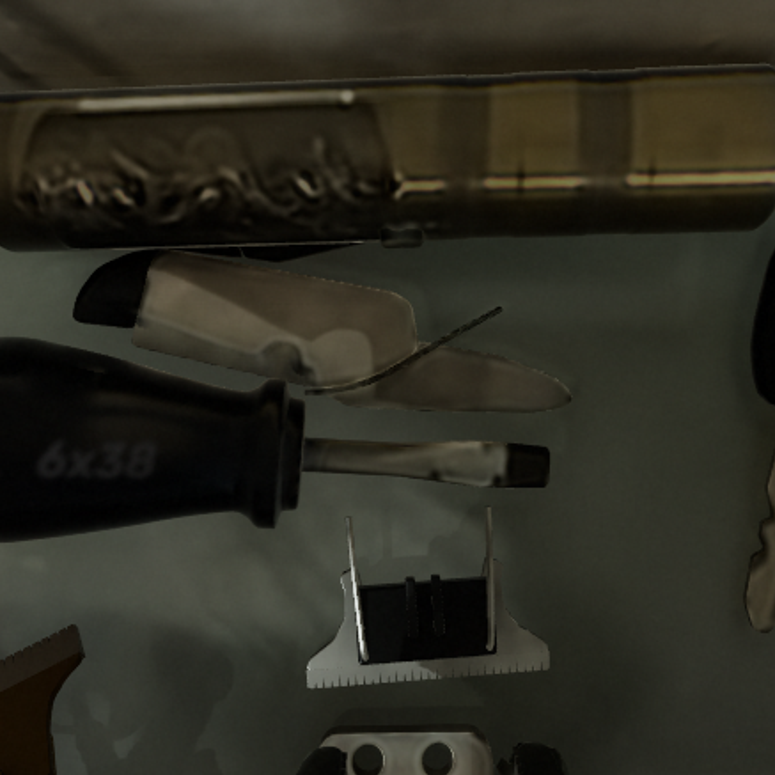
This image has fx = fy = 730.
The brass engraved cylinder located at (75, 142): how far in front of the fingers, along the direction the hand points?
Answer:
3.7 cm.
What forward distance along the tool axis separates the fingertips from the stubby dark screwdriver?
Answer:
1.8 cm.
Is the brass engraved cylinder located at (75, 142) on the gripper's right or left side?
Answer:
Left.
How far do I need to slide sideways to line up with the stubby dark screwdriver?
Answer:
Left: 4.3 cm.
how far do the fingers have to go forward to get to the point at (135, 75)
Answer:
5.4 cm.
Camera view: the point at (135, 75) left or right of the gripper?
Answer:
Left.
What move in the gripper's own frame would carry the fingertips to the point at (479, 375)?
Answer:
Right: 0.9 cm; up: 3.5 cm; forward: 4.2 cm.
